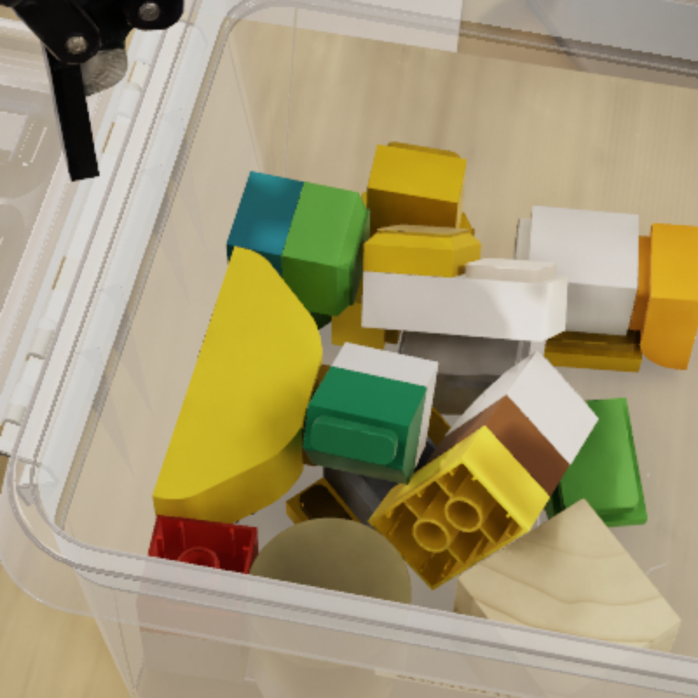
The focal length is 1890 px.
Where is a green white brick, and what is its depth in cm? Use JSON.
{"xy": [363, 437], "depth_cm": 57.7}
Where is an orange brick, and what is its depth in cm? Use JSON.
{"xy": [683, 269], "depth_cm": 66.7}
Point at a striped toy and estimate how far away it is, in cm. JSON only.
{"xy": [513, 447], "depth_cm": 60.3}
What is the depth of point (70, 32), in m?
0.444
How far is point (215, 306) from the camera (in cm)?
62.1
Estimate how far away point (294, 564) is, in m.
0.588
